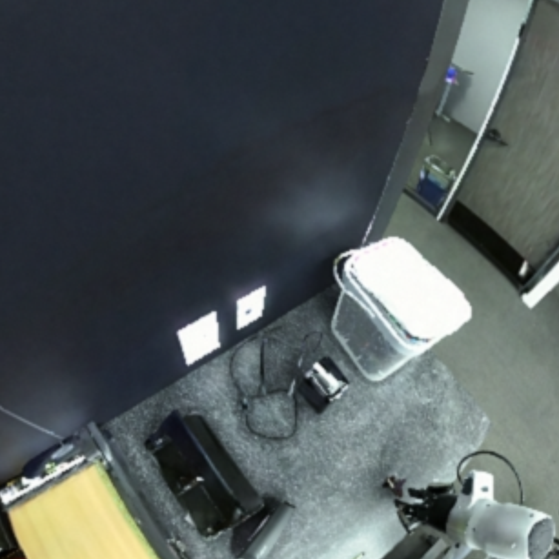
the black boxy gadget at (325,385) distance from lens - 63.3cm
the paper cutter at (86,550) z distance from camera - 39.1cm
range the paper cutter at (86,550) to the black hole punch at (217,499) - 31.5cm
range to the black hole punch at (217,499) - 46.3cm
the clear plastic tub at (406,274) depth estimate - 64.7cm
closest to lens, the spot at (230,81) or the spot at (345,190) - the spot at (230,81)
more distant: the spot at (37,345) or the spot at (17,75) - the spot at (37,345)
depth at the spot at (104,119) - 24.1cm
